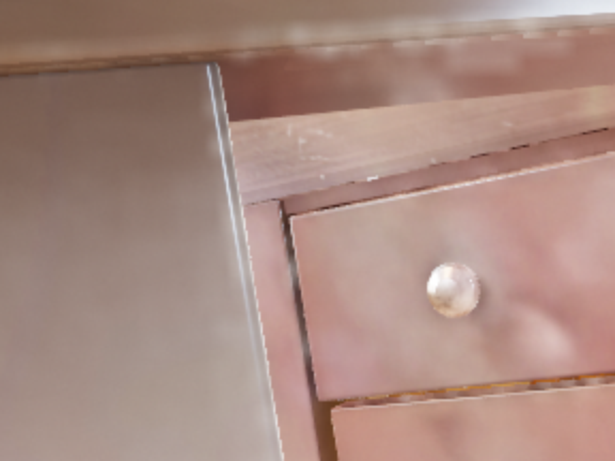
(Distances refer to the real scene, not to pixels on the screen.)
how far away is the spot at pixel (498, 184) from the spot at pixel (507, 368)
88 mm

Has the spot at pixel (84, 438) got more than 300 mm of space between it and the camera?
No

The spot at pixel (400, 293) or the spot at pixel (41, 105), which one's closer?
The spot at pixel (41, 105)

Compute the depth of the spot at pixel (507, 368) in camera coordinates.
341 mm

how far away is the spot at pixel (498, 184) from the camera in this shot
340 mm

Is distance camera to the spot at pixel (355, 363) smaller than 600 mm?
Yes

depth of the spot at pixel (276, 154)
387 mm

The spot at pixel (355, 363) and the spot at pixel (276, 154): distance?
115 mm

